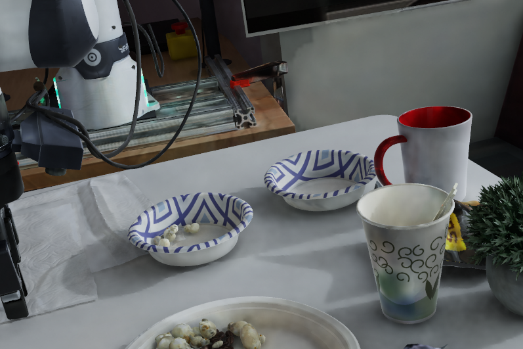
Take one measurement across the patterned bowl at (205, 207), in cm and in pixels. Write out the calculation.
Real span ~ 14.0 cm
Edges: (128, 238), (250, 221)
Apparent span = sqrt((250 - 128)**2 + (238 - 221)**2) = 123 px
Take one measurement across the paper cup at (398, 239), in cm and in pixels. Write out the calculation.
Real span ~ 13.1 cm
Edges: (385, 316), (409, 183)
Apparent span = sqrt((409 - 385)**2 + (316 - 183)**2) = 135 px
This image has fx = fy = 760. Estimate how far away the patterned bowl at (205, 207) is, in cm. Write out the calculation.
Depth = focal length * real span / apparent span = 760 * 14.0 / 123 = 86.5 cm
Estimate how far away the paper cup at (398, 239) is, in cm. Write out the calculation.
Depth = focal length * real span / apparent span = 760 * 13.1 / 135 = 73.7 cm
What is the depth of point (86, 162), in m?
1.266
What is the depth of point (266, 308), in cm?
74.6
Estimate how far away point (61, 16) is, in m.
0.724
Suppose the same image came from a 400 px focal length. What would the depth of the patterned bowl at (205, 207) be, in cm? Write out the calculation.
Depth = focal length * real span / apparent span = 400 * 14.0 / 123 = 45.5 cm
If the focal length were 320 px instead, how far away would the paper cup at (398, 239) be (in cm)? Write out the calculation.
Depth = focal length * real span / apparent span = 320 * 13.1 / 135 = 31.1 cm
